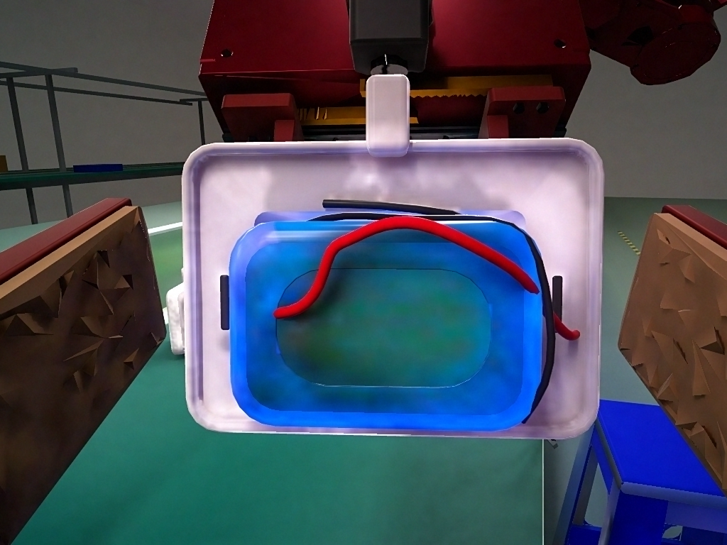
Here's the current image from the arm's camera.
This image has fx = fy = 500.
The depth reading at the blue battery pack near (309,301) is 8 centimetres.
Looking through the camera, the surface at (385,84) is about 10 centimetres away.
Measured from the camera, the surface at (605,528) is 78 centimetres away.
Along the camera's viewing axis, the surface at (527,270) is 9 centimetres out.
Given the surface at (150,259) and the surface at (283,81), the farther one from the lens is the surface at (283,81).
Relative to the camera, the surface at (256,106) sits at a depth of 18 centimetres.
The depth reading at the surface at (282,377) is 9 centimetres.
